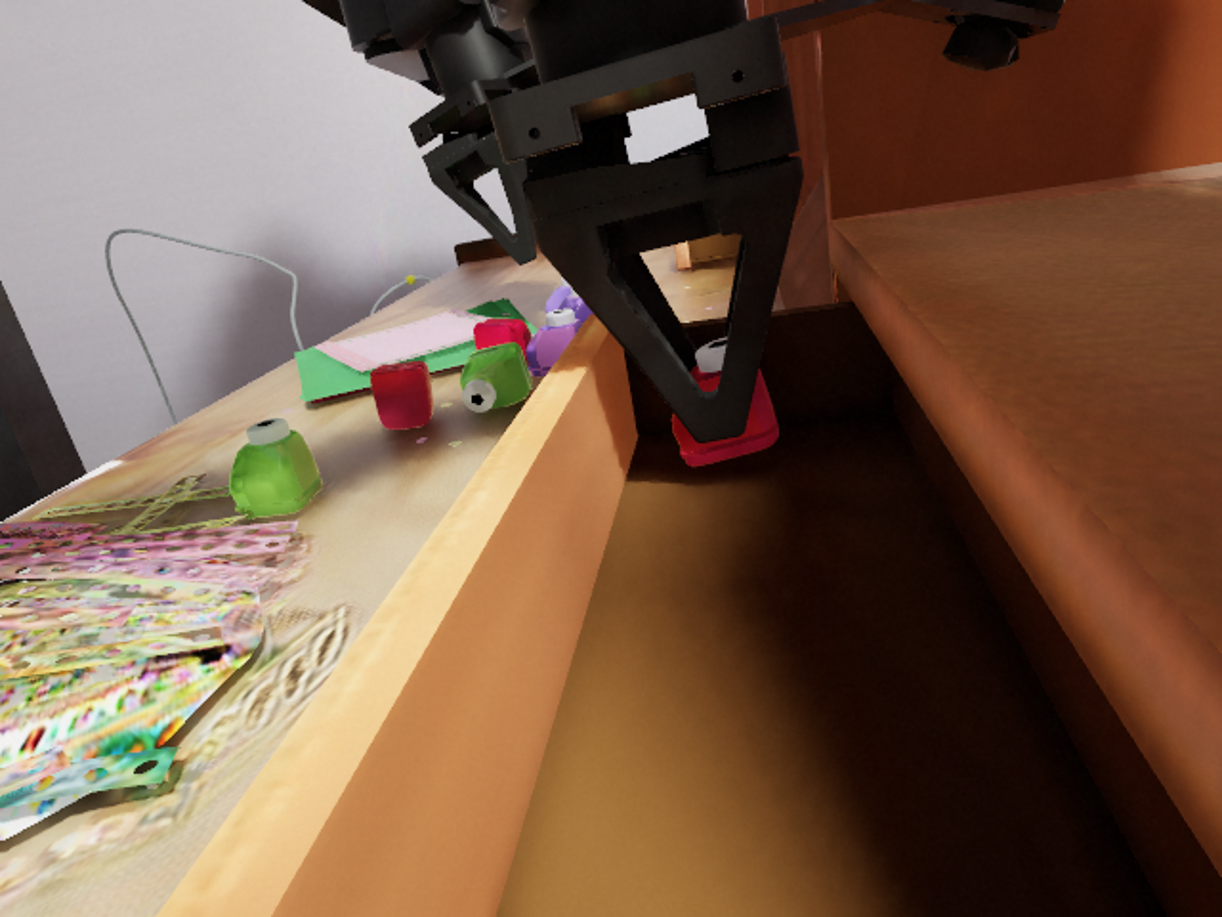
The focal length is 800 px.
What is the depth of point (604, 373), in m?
0.247
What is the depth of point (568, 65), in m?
0.195
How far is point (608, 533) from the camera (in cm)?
22.9
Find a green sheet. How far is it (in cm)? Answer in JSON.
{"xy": [312, 365], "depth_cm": 52.6}
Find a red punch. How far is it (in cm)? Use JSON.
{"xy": [757, 440], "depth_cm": 23.6}
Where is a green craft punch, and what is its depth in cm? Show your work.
Location: (487, 375)
Edges: (461, 385), (528, 369)
Span in the image = √((528 − 461)² + (385 − 369)²) = 69 px
Physical span ≈ 3.5 cm
Depth = focal length × physical span ÷ span in the image = 800 × 3.5 ÷ 69 = 40.6 cm
